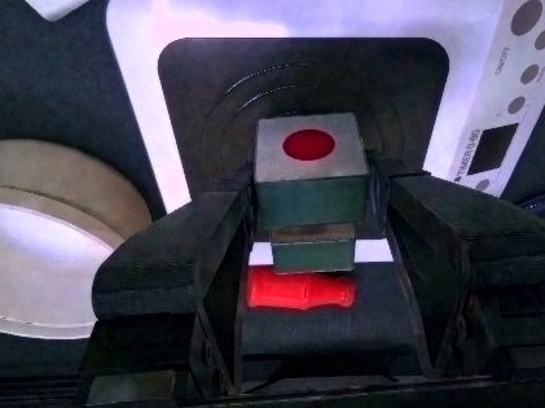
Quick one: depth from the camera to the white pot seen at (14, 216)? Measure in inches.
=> 10.5
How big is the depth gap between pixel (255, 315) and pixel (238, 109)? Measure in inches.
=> 6.9
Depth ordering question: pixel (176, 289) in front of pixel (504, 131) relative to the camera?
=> yep
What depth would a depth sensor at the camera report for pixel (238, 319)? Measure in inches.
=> 4.7
